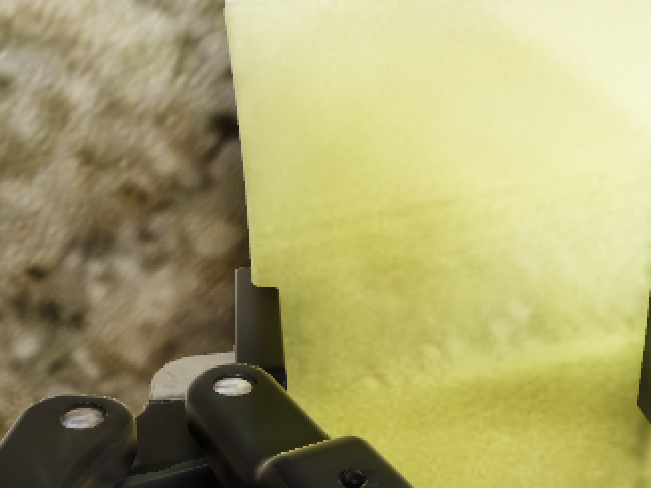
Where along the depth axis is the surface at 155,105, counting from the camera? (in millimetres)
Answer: 161 mm.
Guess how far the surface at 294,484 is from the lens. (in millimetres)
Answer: 97 mm.
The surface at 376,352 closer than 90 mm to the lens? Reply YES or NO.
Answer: NO.
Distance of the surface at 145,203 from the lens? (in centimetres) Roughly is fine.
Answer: 17 cm.
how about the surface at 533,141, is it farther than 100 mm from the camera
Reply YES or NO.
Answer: YES.
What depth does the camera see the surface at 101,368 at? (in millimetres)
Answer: 178 mm.
